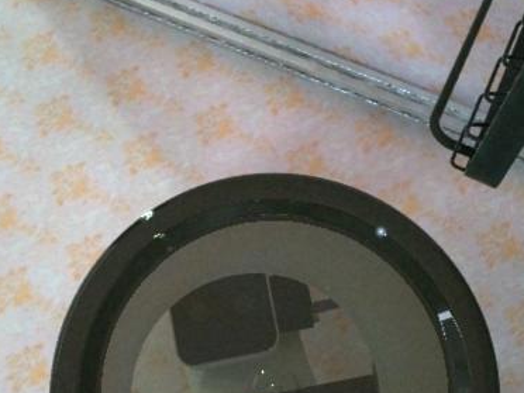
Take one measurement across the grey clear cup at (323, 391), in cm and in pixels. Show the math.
Real span ≈ 5.9 cm
Opposite edges: (49, 391), (500, 391)
Apparent span = 500 - 49 = 451 px
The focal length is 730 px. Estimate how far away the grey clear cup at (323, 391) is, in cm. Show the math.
Distance = focal length × real span / apparent span = 730 × 5.9 / 451 = 9.5 cm
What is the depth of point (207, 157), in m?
0.887
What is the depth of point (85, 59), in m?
0.924
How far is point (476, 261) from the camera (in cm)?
84.6
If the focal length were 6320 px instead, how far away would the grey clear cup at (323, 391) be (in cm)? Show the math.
Distance = focal length × real span / apparent span = 6320 × 5.9 / 451 = 82.7 cm
